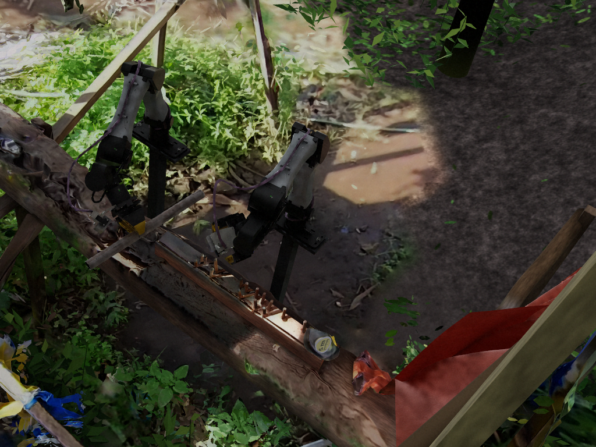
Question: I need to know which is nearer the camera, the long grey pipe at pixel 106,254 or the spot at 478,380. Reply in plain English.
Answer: Looking at the long grey pipe at pixel 106,254 and the spot at 478,380, the camera sits closer to the spot at 478,380.

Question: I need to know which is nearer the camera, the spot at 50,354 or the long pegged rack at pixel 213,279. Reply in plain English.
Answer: Looking at the spot at 50,354 and the long pegged rack at pixel 213,279, the camera sits closer to the long pegged rack at pixel 213,279.

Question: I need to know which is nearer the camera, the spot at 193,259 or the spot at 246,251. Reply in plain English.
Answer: Looking at the spot at 193,259 and the spot at 246,251, the camera sits closer to the spot at 246,251.

